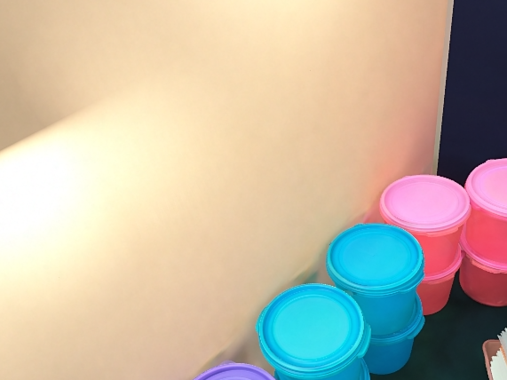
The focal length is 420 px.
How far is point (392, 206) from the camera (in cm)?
104.2
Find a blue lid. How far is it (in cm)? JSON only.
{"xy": [334, 336], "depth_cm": 79.0}
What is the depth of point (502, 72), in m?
0.999
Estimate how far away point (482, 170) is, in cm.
105.4
